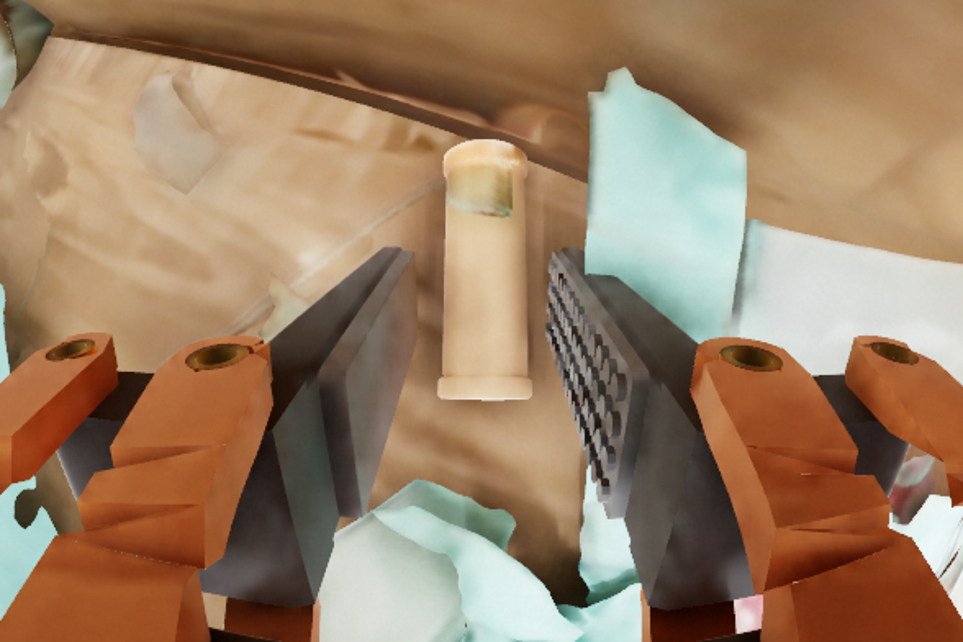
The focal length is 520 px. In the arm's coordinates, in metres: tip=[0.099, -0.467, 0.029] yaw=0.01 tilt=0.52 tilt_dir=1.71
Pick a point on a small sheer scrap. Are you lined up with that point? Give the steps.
Small sheer scrap: at (171, 151)
Going straight down, the gripper lands at: (485, 309)
Offset right in the picture ≈ -0.103 m
Offset up in the picture ≈ 0.056 m
Picture right, in the arm's axes = (cos(yaw), sin(yaw)) = (cos(0.01), sin(0.01)) = (1.000, 0.010)
Picture up, in the arm's axes = (-sin(yaw), cos(yaw)) = (-0.010, 1.000)
Move = offset right × picture right + offset up × picture up = -0.103 × (1.000, 0.010) + 0.056 × (-0.010, 1.000) = (-0.104, 0.055) m
New position = tip + move = (0.099, -0.467) + (-0.104, 0.055) = (-0.005, -0.412) m
Length of the move = √((-0.104)² + 0.055²) = 0.118 m
Lined up (within 0.02 m)? 0.118 ≥ 0.02, so no
